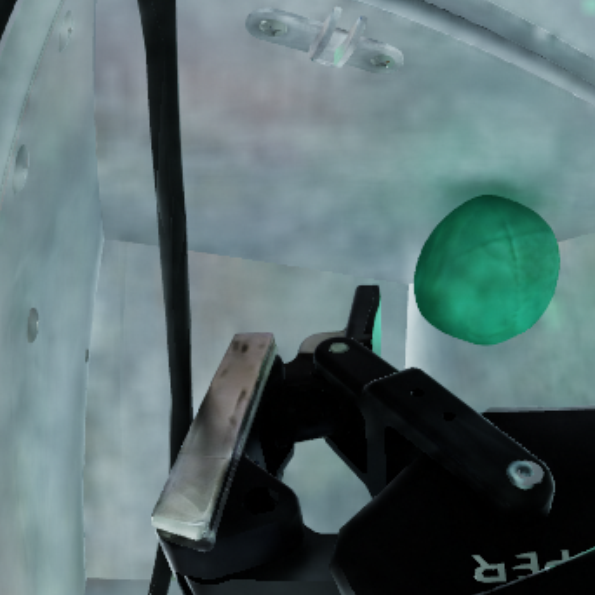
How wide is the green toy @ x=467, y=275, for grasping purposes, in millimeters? Looks like 58 mm.
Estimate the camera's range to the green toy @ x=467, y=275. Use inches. Approximately 7.9 in.
